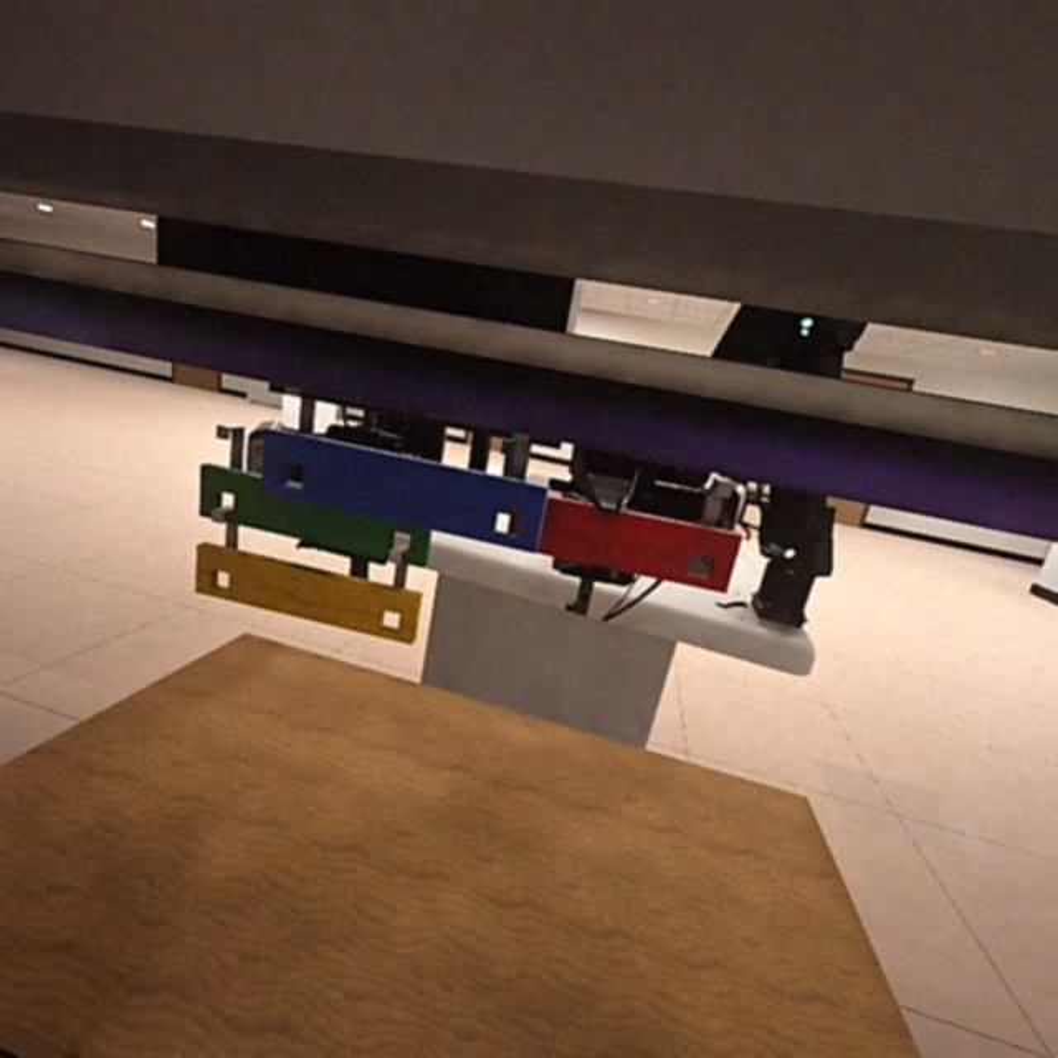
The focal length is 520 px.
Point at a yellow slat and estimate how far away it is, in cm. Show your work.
Pixel: (321, 592)
Edges: (196, 547), (421, 597)
Apparent size = √((421 - 196)² + (597 - 547)²) = 230 px
True size ≈ 16.0 cm
Distance = focal length · true size / apparent size = 520 · 16.0 / 230 = 36.2 cm
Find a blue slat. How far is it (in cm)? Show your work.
Pixel: (414, 505)
Edges: (264, 435), (547, 498)
Apparent size = √((547 - 264)² + (498 - 435)²) = 290 px
True size ≈ 15.9 cm
Distance = focal length · true size / apparent size = 520 · 15.9 / 290 = 28.5 cm
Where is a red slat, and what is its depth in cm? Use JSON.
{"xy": [650, 536], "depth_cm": 30.4}
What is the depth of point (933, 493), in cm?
14.6
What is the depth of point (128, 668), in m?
1.50
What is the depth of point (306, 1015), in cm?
27.0
